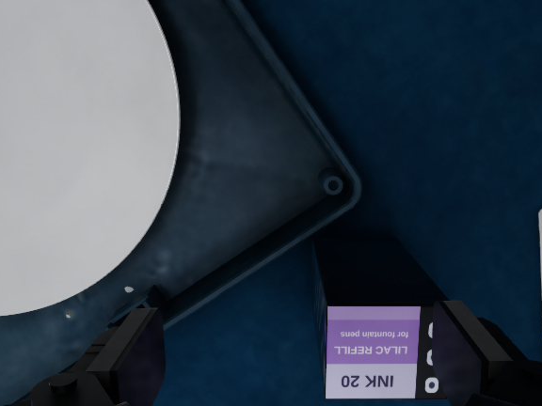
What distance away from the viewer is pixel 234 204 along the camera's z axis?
0.924 ft

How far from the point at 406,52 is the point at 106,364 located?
0.218 meters

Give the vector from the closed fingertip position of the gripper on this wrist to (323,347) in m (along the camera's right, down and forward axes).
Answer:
(0.013, 0.020, 0.058)

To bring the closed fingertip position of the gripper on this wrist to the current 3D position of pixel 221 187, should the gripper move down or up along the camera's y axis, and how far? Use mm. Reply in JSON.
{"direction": "up", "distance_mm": 45}

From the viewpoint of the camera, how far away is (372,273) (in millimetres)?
226

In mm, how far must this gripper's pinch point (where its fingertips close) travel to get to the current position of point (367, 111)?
157

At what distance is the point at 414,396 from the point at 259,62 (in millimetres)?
172

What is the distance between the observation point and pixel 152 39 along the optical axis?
9.77 inches

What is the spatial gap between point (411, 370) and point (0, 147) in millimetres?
224

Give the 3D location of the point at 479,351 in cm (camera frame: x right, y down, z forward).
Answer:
(4.5, 3.2, 11.2)

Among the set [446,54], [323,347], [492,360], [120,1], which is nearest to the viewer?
[492,360]

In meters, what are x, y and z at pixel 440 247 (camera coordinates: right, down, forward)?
(0.095, 0.025, 0.288)

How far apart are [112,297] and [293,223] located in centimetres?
10.8

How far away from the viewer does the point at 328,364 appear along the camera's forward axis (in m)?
0.196

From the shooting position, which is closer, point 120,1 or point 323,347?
point 323,347

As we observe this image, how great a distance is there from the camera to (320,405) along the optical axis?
0.308m

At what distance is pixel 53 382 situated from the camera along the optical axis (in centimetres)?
10.3

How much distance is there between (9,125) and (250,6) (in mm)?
135

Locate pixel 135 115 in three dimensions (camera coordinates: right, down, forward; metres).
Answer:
(-0.066, -0.043, 0.261)

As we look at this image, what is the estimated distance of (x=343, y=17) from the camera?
10.49 inches

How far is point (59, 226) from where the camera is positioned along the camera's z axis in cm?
27.5

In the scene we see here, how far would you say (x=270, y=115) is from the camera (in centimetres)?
27.2

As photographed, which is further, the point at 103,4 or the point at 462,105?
the point at 462,105

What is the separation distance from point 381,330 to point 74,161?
175 mm

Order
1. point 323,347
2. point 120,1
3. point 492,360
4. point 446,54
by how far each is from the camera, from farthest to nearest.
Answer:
point 446,54 > point 120,1 > point 323,347 > point 492,360

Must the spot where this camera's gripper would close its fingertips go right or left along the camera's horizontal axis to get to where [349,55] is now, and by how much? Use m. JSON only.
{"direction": "right", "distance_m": 0.033}

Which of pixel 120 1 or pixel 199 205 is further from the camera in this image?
pixel 199 205
